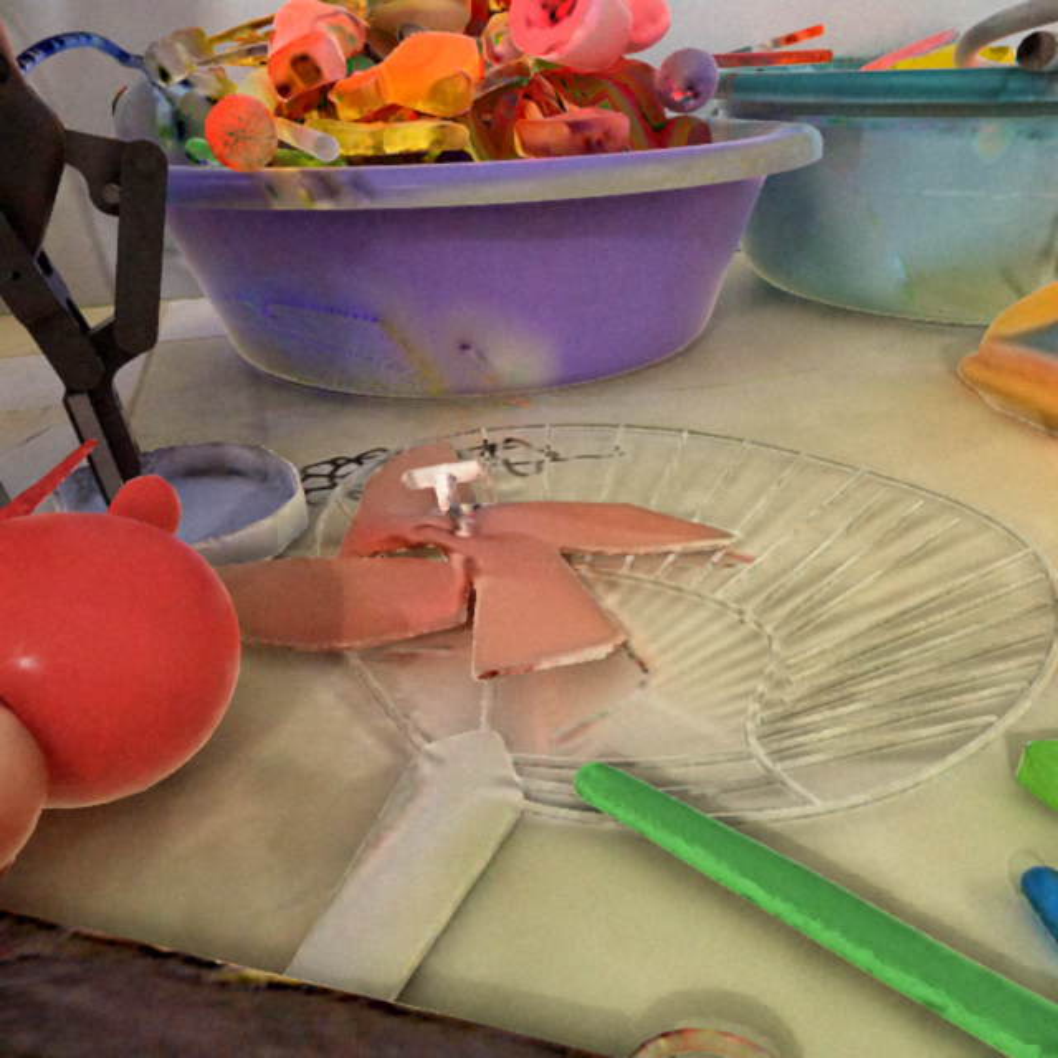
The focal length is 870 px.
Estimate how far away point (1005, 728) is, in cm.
19.1
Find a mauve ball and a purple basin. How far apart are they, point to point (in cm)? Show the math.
Mauve ball: pixel (691, 76), depth: about 35.3 cm
Purple basin: pixel (536, 235), depth: about 34.1 cm
Gap in the image plane: about 9.3 cm
Depth gap = 35.3 - 34.1 = 1.2 cm
Distance = sqrt(gap in the image plane^2 + depth gap^2) = sqrt(9.3^2 + 1.2^2) = 9.4 cm
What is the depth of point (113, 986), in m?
0.138
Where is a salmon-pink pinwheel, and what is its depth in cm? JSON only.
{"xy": [514, 539], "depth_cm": 25.3}
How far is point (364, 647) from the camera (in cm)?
22.0
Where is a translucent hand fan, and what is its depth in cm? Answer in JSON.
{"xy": [376, 934], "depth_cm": 14.7}
